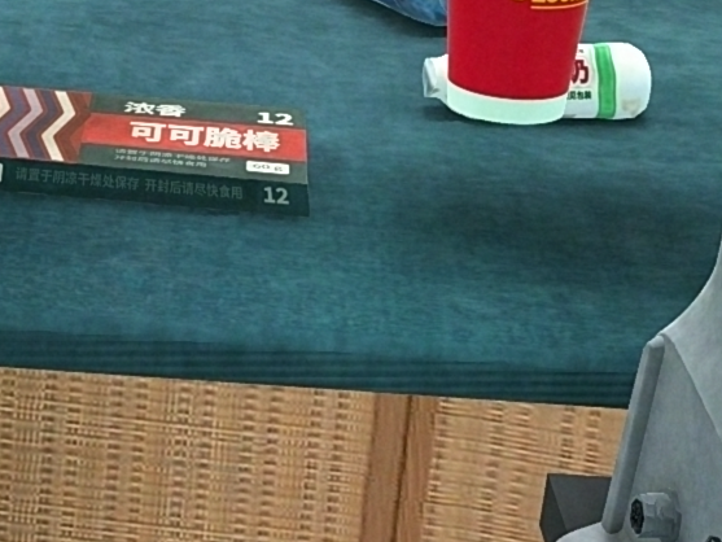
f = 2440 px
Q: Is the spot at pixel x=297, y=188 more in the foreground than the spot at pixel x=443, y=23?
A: yes
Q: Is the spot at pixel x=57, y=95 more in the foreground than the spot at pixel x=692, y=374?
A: no
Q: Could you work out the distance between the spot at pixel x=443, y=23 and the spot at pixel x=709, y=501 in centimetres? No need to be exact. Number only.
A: 69
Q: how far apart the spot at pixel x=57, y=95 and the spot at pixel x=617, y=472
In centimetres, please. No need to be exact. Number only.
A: 46
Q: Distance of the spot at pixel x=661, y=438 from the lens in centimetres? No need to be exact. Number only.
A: 77
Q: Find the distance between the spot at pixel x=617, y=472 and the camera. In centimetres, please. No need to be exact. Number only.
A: 80
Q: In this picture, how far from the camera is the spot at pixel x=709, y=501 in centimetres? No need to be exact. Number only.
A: 73
